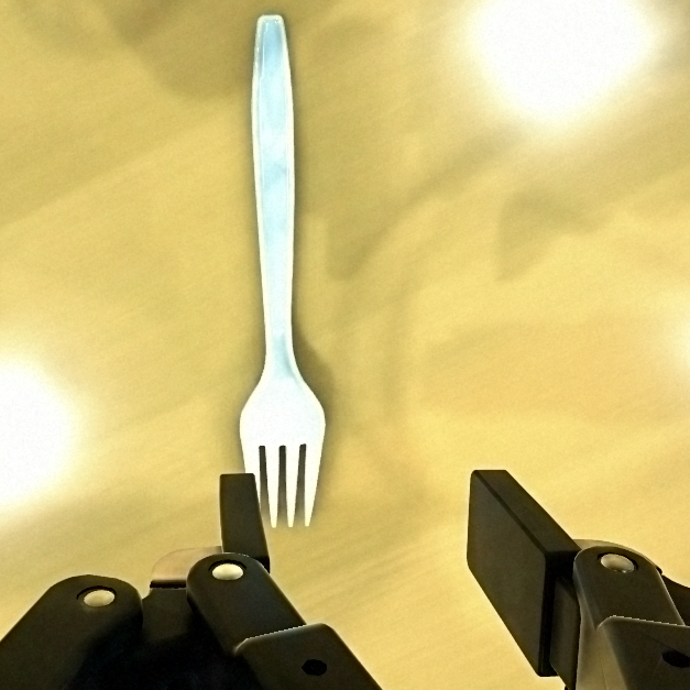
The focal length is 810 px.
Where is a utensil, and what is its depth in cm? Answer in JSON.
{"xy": [289, 406], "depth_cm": 24.3}
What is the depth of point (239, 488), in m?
0.155
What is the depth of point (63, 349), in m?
0.255
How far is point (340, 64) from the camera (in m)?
0.239
